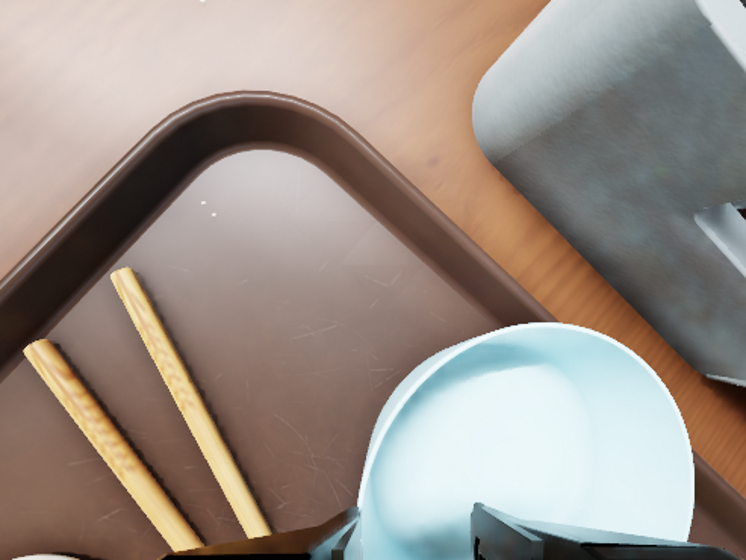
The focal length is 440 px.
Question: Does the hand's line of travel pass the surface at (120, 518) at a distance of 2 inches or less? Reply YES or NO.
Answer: NO

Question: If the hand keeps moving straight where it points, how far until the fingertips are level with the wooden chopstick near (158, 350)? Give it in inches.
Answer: 1.3 inches

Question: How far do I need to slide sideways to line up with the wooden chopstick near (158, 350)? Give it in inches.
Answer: 3.4 inches to the left

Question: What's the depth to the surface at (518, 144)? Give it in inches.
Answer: 6.6 inches

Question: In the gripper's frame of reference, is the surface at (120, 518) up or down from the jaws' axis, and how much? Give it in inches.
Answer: 0.6 inches down

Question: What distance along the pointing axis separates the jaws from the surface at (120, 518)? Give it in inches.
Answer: 1.4 inches

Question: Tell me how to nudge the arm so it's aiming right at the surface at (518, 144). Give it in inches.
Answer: 1.6 inches to the right, then 4.7 inches up

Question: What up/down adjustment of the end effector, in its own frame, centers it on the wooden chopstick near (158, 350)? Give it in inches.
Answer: 1.8 inches up

